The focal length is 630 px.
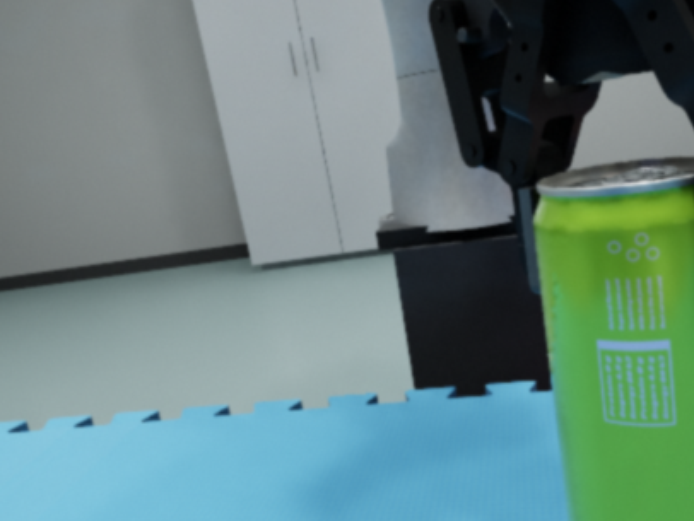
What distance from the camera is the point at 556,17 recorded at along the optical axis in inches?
6.77

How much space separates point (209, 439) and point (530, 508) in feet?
0.741

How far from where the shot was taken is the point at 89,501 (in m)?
0.387

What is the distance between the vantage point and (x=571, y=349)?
175 millimetres

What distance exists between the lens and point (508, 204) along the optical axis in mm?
553

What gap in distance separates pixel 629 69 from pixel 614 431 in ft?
0.326

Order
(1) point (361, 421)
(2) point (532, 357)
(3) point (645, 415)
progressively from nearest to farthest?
(3) point (645, 415) < (1) point (361, 421) < (2) point (532, 357)

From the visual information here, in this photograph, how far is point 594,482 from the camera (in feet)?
0.593

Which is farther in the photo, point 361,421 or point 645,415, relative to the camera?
point 361,421

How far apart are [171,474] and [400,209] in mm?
316

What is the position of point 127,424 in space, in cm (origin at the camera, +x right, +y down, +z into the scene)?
(-15.8, 12.1, 48.6)

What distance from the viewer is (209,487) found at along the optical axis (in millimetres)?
373

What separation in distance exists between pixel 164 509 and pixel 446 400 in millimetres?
183

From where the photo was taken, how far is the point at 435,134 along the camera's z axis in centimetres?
55.6

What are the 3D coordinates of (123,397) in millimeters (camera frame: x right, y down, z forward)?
(-582, 365, 1761)

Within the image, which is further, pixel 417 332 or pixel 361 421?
pixel 417 332

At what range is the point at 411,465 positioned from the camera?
35.2 cm
